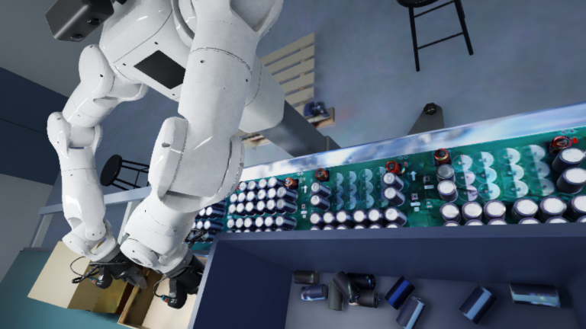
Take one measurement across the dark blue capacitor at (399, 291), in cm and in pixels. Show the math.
True span ≈ 6.9 cm
Opposite edges: (388, 306), (408, 281)
Span in pixels = √((408 - 388)² + (306 - 281)²) = 32 px
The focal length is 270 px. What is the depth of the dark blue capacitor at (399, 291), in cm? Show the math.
Distance = focal length × true span / span in pixels = 270 × 6.9 / 32 = 58.2 cm
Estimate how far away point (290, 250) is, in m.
0.547
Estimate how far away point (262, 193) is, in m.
0.883
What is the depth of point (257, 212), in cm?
90.9
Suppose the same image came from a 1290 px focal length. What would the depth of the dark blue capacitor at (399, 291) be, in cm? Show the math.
Distance = focal length × true span / span in pixels = 1290 × 6.9 / 32 = 278.2 cm
